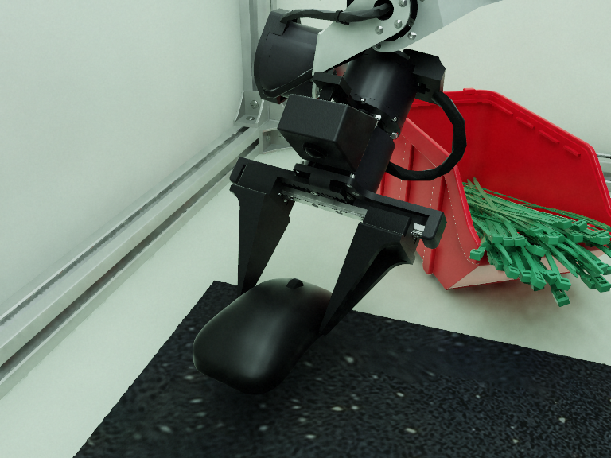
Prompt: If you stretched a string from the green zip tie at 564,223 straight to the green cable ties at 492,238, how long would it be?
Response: Around 58 mm

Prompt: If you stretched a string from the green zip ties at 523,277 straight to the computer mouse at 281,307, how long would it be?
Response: Around 173 mm

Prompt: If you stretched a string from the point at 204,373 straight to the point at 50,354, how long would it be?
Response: Around 184 mm

